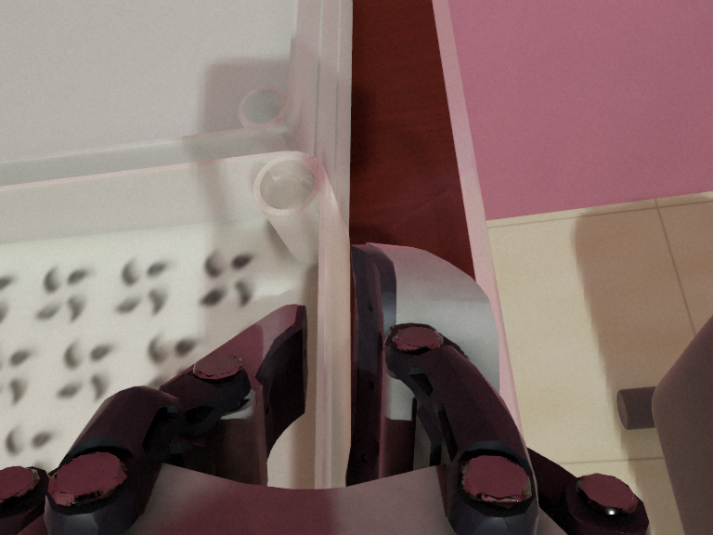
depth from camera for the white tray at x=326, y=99 26.9 centimeters.
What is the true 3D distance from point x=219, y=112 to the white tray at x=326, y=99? 4.6 centimeters.
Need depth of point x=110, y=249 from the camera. 19.5 centimeters.
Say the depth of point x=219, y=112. 25.5 centimeters.
